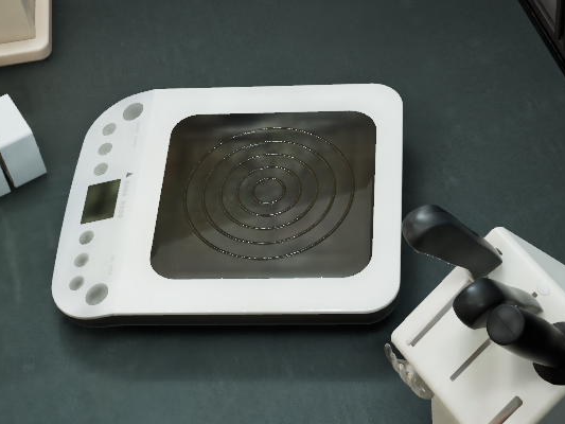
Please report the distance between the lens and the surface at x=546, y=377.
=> approximately 46.6 centimeters
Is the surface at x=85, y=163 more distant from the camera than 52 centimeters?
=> yes
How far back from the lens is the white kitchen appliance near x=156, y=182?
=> approximately 67.1 centimeters
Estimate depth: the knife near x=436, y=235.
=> approximately 45.9 centimeters
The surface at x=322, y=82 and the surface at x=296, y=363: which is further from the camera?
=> the surface at x=322, y=82
